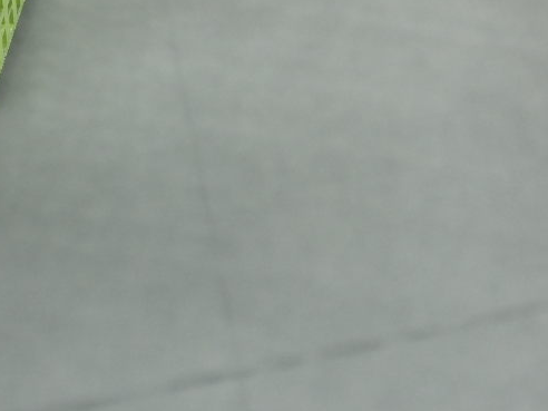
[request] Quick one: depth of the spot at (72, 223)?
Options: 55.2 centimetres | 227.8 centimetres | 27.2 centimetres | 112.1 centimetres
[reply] 55.2 centimetres
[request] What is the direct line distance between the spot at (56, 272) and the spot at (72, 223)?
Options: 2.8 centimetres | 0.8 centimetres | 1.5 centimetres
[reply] 2.8 centimetres
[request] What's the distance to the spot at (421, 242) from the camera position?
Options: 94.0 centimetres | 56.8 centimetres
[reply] 56.8 centimetres
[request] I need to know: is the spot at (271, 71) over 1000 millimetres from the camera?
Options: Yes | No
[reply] No
